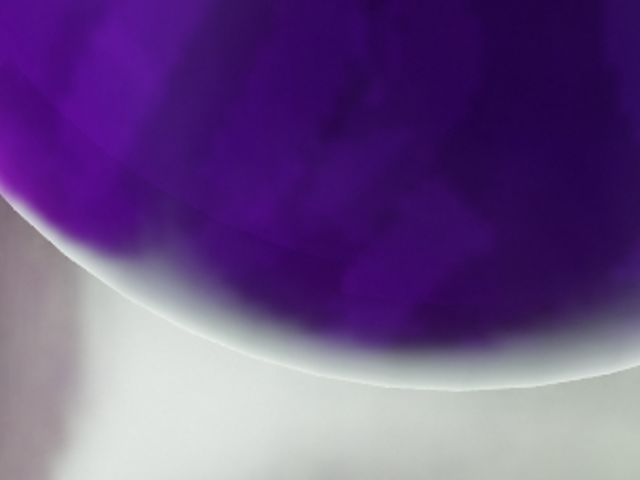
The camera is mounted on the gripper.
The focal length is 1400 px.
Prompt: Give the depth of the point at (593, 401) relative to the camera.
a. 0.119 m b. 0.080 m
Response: a. 0.119 m

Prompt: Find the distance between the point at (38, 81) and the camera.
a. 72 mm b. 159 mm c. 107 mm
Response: a. 72 mm

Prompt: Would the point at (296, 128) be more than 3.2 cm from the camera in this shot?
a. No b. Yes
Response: b. Yes

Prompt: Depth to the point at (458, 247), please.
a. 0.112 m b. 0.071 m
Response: b. 0.071 m

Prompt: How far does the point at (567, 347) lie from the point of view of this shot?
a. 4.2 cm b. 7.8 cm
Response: b. 7.8 cm

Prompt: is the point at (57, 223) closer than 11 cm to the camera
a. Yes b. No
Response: a. Yes

